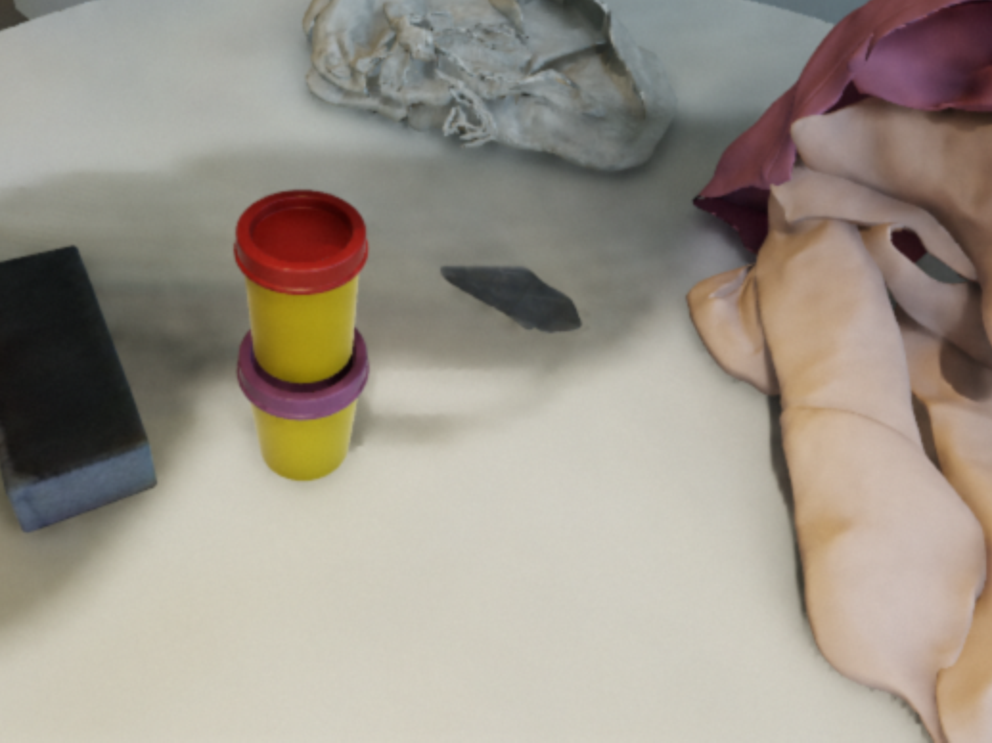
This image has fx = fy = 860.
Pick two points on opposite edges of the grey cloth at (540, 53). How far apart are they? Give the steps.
True size ≈ 24.8 cm
Opposite edges: (304, 14), (668, 75)
Size in the image = √((668 − 304)² + (75 − 14)²) = 369 px
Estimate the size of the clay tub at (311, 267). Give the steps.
True size ≈ 6.7 cm
Opposite edges: (300, 190), (300, 382)
Size in the image = 382 − 190 = 192 px
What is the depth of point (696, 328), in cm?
41.8
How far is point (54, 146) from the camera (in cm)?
49.4
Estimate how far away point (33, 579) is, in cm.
30.5
